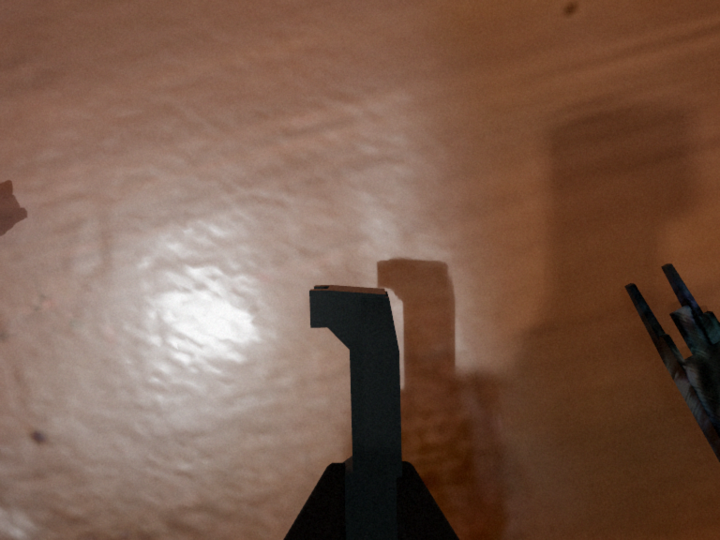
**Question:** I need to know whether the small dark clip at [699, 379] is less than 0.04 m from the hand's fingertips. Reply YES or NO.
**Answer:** NO

